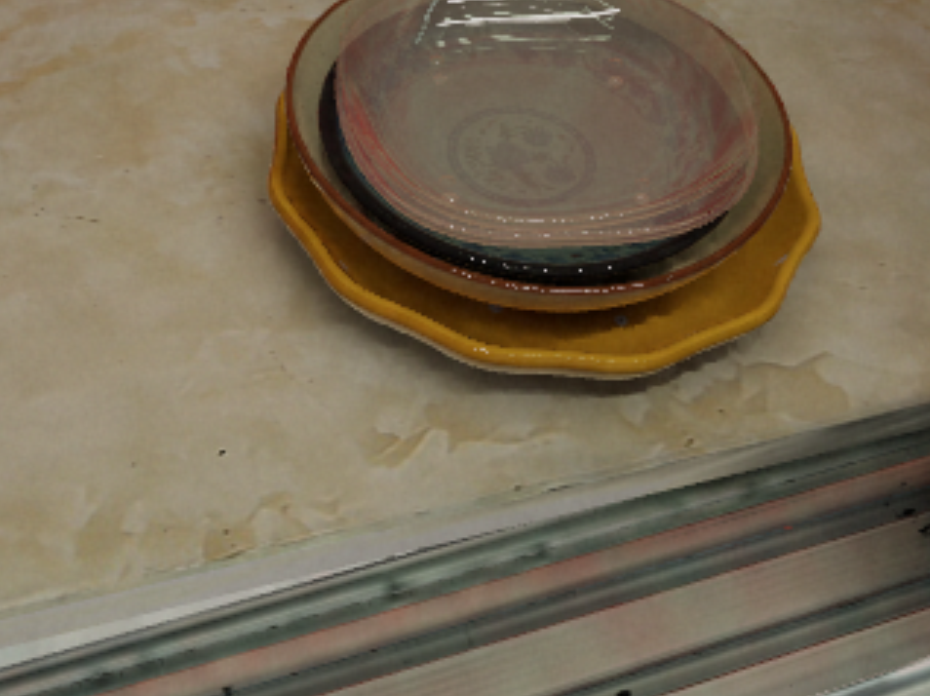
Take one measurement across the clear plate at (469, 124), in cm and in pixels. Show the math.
Actual size ≈ 14.1 cm
Edge pixels: (342, 89), (756, 89)
Apparent size = 756 - 342 = 414 px
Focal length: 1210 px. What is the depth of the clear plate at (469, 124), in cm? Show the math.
Distance = focal length × actual size / apparent size = 1210 × 14.1 / 414 = 41.2 cm
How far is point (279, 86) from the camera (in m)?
0.482
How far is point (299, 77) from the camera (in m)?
0.417
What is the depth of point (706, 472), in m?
0.398
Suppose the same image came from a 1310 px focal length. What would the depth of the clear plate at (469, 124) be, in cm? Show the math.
Distance = focal length × actual size / apparent size = 1310 × 14.1 / 414 = 44.6 cm
